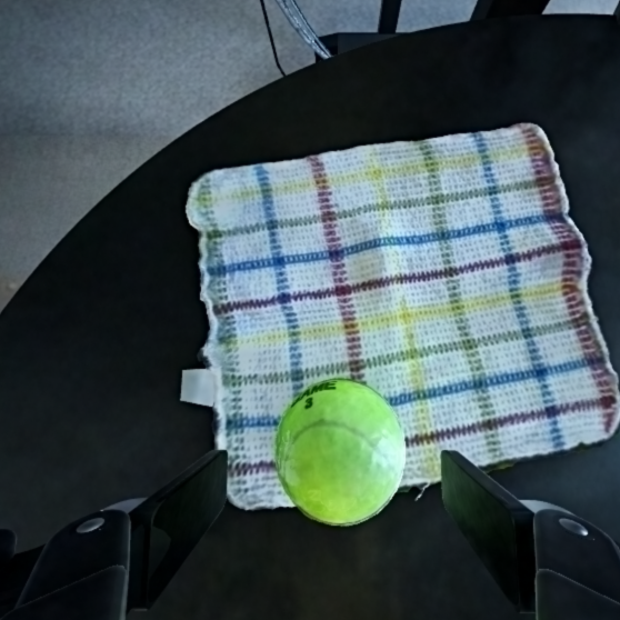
- the tennis ball_width: 6.1 centimetres
- camera-to-tennis ball distance: 9.0 centimetres
